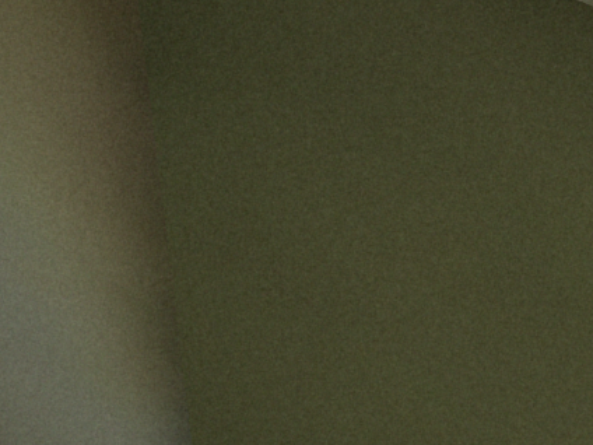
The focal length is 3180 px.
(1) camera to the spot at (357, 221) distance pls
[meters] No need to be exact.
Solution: 3.9 metres from the camera.
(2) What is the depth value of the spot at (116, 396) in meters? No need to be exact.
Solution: I'd estimate 4.7 metres.
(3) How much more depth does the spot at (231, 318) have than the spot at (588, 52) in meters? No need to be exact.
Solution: 0.9 metres behind.
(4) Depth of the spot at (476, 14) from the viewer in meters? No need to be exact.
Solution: 3.4 metres or so.
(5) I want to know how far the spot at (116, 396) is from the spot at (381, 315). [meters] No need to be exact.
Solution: Best guess: 0.8 metres.
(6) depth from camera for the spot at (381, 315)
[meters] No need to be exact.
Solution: 4.0 metres.
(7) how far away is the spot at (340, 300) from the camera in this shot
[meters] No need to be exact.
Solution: 4.0 metres, roughly.
